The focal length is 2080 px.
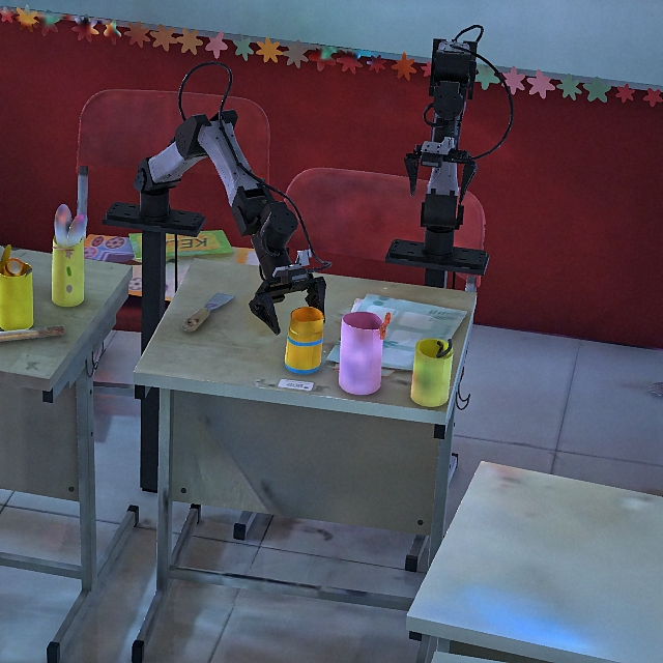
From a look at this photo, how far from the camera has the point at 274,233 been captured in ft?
12.825

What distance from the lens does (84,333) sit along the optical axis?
4.057 metres

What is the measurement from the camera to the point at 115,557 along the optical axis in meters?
4.539

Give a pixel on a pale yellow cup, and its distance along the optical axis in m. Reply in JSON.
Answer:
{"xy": [67, 253], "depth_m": 4.083}

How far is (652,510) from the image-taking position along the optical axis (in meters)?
3.590

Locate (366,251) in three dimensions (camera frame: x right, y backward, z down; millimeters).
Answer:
(78, -4702, -181)

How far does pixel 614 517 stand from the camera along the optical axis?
140.34 inches

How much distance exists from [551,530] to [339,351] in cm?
66.9

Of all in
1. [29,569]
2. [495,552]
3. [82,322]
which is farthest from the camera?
[29,569]

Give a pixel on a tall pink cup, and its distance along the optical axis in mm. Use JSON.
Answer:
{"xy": [358, 336], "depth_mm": 3818}

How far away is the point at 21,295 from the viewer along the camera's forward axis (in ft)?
13.125

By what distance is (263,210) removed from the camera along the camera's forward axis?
3.944 metres

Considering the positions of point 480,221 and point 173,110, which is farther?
point 173,110

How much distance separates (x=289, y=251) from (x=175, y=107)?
56.0cm

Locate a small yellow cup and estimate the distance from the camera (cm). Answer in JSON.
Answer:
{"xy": [423, 386], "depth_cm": 383.7}

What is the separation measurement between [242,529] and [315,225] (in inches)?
27.67

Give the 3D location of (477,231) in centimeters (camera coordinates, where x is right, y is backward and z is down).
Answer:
(32.2, -460.1, -22.1)

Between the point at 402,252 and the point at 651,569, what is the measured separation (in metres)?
1.159

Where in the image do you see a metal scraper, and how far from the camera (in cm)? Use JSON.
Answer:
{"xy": [192, 320], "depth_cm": 407.1}

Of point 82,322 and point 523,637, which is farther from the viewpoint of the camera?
point 82,322

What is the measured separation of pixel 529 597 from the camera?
3.347 meters
